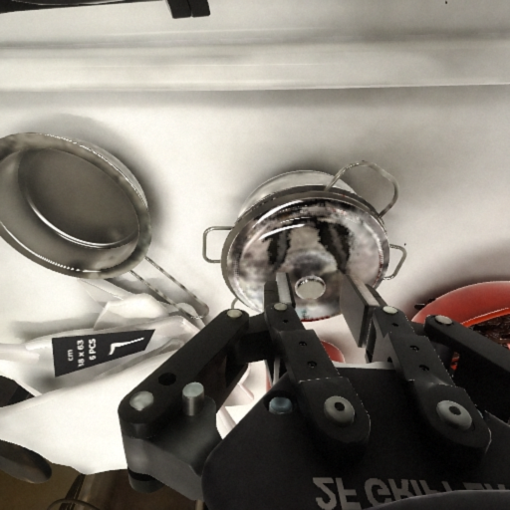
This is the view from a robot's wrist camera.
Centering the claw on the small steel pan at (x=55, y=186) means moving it 16.5 cm to the left and 5.0 cm up.
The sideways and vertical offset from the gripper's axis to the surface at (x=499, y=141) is 11.2 cm to the right and 7.7 cm up.
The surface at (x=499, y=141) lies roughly 14.2 cm from the fingertips.
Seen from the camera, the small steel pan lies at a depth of 20.1 cm.
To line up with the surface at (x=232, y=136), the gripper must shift left.
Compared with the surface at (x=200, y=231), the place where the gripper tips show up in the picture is lower.
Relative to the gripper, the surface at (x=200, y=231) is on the left.
